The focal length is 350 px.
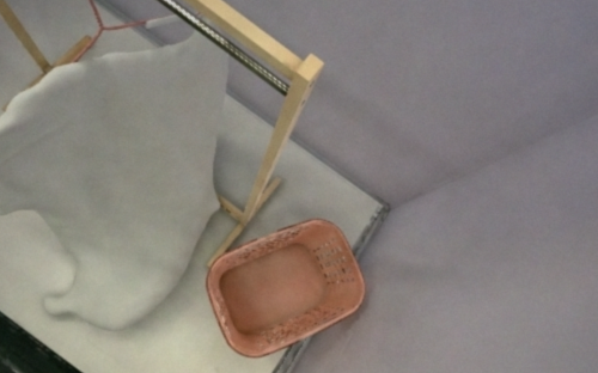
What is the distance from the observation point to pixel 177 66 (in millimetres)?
503

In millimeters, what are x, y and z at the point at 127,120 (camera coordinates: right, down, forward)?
(-265, -100, 522)

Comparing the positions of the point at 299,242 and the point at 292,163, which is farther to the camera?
the point at 292,163

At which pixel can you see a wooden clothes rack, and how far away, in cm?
(294, 96), 30.6 cm

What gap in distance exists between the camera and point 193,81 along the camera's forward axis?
542mm

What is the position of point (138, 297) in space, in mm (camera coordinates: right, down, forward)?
(-323, 221, 657)

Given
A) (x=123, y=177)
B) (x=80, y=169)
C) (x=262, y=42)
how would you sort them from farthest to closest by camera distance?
(x=123, y=177) > (x=80, y=169) > (x=262, y=42)

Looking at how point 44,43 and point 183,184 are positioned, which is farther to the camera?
point 44,43

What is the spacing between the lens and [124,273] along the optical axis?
0.682 metres

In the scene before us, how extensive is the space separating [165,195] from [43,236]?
316mm

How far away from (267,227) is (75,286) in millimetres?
441

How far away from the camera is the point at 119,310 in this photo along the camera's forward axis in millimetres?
647

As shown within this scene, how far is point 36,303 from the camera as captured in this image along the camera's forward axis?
68.1 centimetres

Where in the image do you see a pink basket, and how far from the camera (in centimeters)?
(292, 276), 83.5 centimeters

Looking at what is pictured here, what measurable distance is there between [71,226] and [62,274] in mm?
165

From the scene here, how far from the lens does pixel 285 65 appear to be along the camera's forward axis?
28.9 cm

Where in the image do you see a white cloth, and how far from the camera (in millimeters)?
(141,219), 693 millimeters

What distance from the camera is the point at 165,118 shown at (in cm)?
54.7

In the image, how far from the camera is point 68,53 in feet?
2.775

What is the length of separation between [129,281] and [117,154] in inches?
10.49
